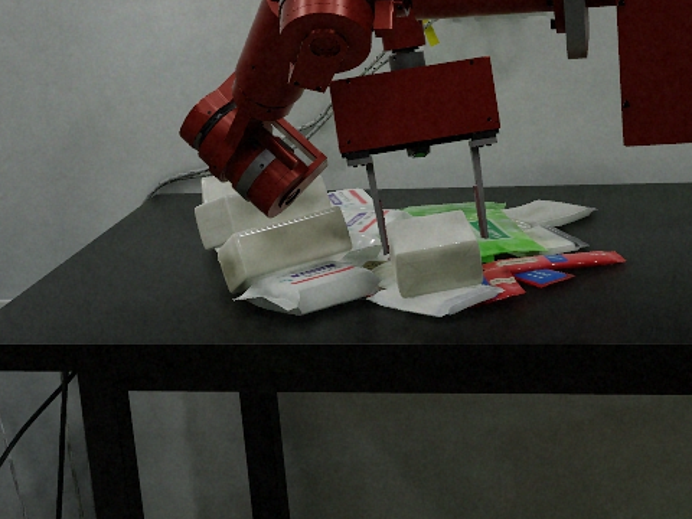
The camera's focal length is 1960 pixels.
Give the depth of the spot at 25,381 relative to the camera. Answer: About 2.68m.
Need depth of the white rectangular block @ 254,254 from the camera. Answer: About 2.00m.
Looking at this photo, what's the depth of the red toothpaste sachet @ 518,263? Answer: About 2.05m.
